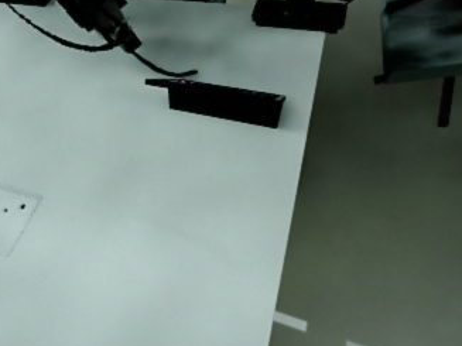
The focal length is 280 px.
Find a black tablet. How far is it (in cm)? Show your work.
Pixel: (255, 105)
Edge pixels: (168, 93), (281, 112)
Size in pixels = √((281 - 168)² + (112 - 93)²) = 115 px
Actual size ≈ 22.3 cm
Depth = focal length × actual size / size in pixels = 280 × 22.3 / 115 = 54.3 cm
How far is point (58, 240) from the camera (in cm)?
47.8
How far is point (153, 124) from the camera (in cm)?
56.1
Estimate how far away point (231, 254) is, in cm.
43.0
